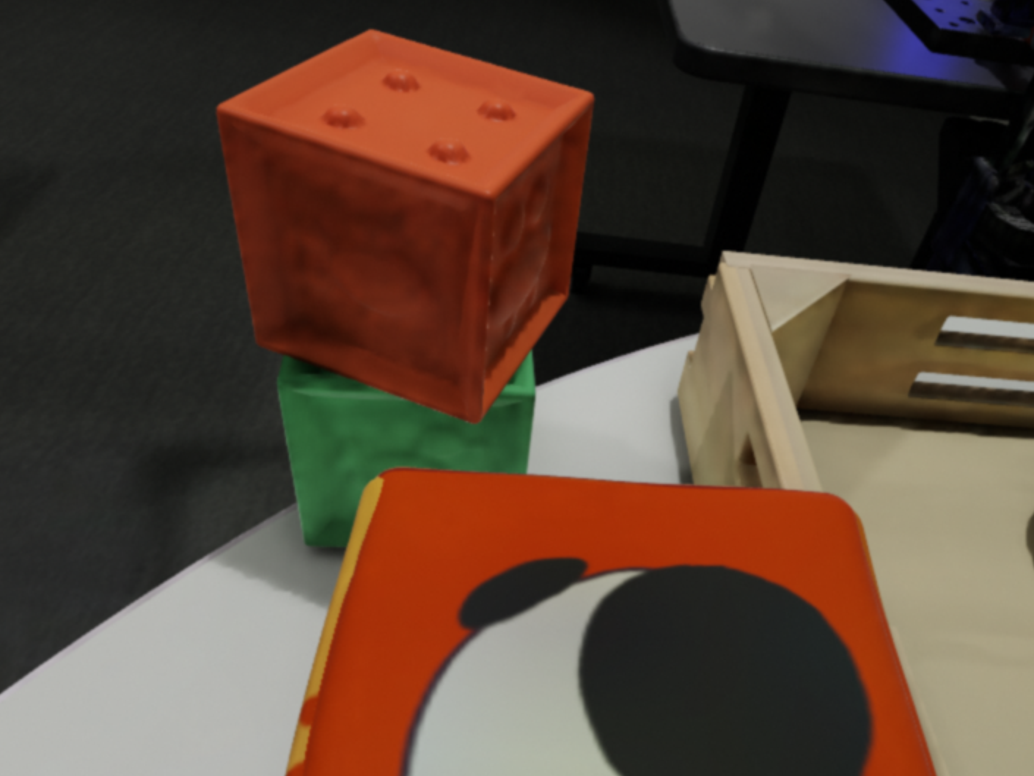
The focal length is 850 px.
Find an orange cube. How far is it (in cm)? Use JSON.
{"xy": [434, 181], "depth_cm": 14.1}
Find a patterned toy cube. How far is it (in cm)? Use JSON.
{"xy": [549, 719], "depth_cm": 9.7}
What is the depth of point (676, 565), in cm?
11.7
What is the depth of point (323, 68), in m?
0.171
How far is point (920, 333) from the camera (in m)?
0.251
